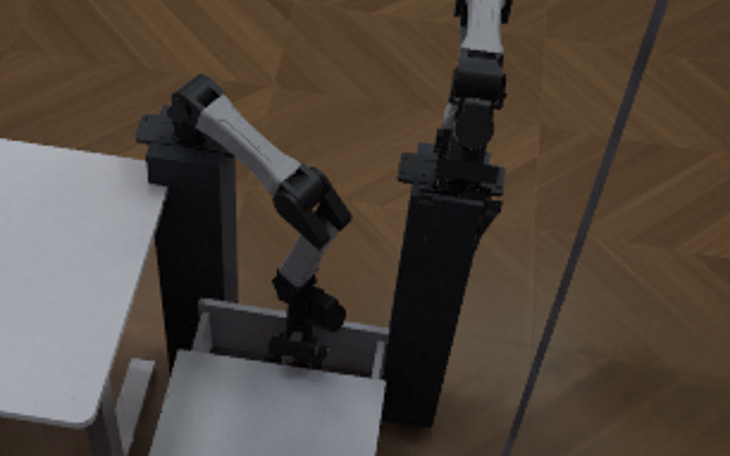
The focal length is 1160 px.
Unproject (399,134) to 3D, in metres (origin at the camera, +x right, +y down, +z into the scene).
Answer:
(0.100, -0.269, 3.400)

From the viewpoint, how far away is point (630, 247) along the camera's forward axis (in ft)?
10.464

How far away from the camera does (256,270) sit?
303.9 centimetres

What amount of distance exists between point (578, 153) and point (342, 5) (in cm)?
91.8

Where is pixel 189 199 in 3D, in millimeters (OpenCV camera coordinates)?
(-340, -55, 2246)

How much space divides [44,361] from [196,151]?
0.495m

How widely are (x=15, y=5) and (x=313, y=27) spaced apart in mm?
927

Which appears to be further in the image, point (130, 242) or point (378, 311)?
point (378, 311)

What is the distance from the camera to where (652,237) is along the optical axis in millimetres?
3218

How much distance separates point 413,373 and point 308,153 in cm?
94.2

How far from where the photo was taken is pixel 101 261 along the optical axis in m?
2.099

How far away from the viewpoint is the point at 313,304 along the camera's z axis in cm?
226.7

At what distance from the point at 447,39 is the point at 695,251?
1.044 m

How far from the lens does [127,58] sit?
3.521 meters

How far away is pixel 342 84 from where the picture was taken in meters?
3.517

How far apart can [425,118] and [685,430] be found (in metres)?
1.199

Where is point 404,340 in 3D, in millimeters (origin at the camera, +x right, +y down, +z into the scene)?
(86, 244, 2507)

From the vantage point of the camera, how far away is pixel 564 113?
11.513ft

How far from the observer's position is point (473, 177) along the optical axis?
1.672 meters
